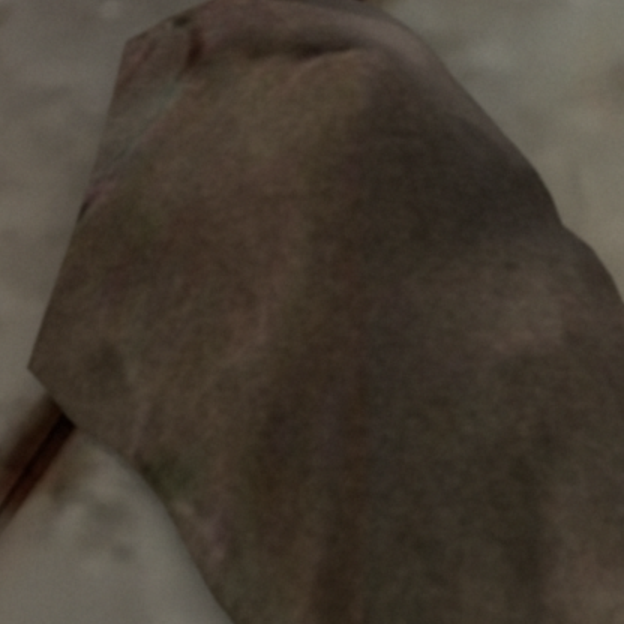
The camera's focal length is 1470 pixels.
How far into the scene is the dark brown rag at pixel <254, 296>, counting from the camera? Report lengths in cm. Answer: 31.3cm
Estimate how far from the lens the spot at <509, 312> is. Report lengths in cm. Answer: 30.7cm
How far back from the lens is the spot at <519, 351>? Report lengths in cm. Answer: 30.1cm
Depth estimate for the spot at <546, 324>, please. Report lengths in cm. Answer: 30.7cm
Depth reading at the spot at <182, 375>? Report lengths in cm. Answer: 30.8cm
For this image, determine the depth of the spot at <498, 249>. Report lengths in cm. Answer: 31.8cm
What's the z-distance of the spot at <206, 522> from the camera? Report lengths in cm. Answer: 29.1cm
